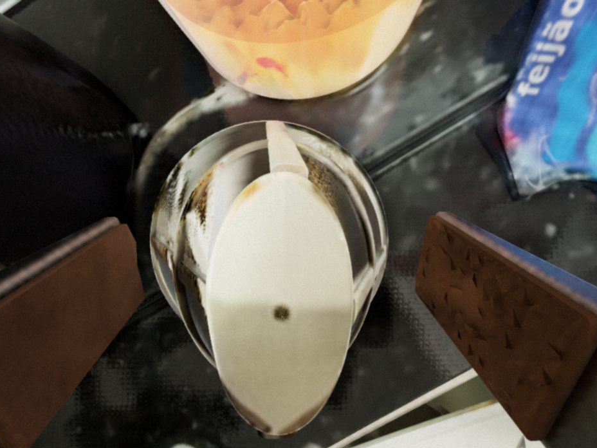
To line the hand up with the point at (480,445), how far left or right, and how far up or down, in cm? Just the number. Positive means right and up.
=> (17.0, -22.4)
What is the forward (approach-axis) distance from the jaw tips to the point at (480,445), in cm? Just the number.
=> 8.0
What is the two-direction offset between the gripper axis and the point at (513,144), in cm? Just the number. Positive means right and up.
=> (12.8, 2.5)
Along the gripper's pointing direction, would the point at (513,144) lie beyond a 20cm advance? Answer yes or no.
=> No.
